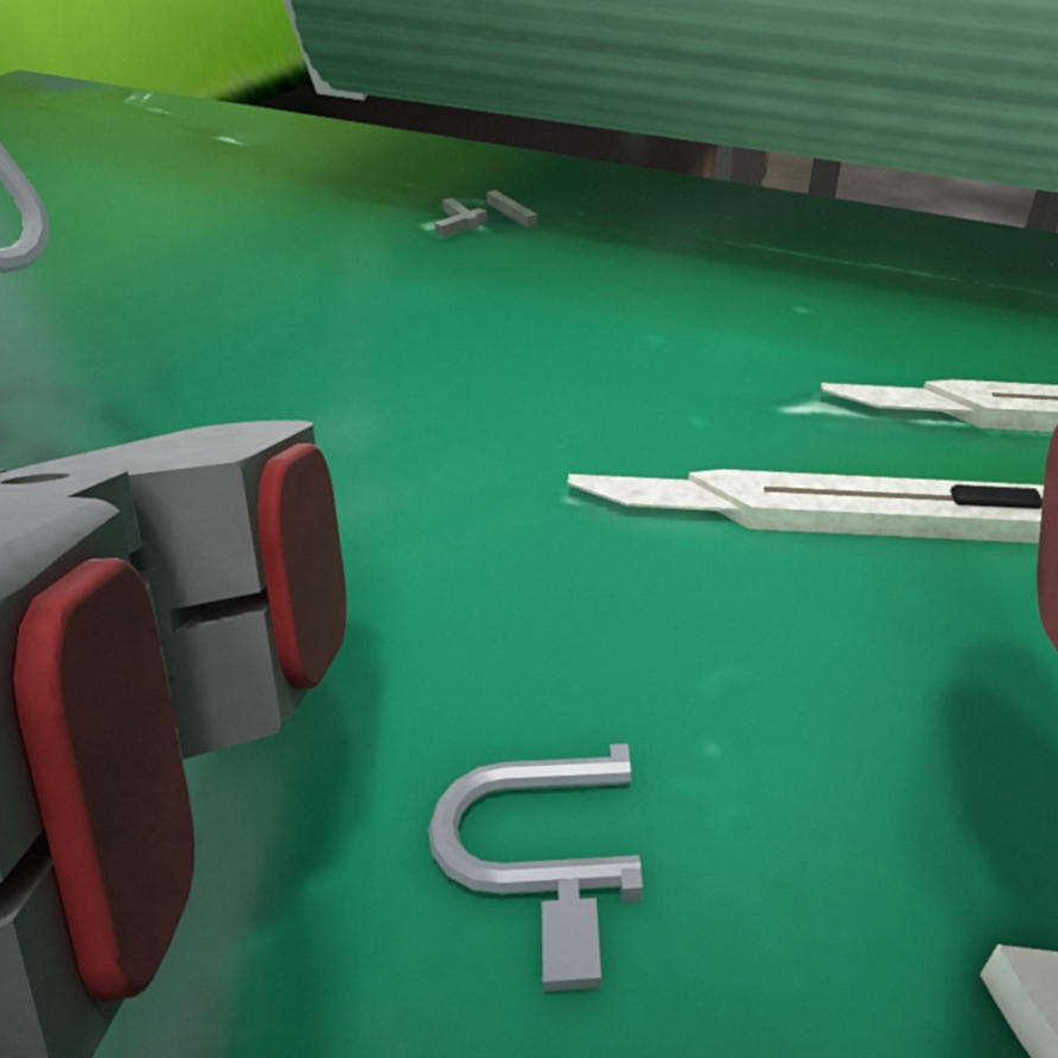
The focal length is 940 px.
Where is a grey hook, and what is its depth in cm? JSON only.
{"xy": [571, 922], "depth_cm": 13.6}
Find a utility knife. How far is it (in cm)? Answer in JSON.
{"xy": [926, 513], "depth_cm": 21.0}
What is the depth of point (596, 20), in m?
0.279
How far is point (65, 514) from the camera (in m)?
0.074
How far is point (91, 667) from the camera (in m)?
0.064
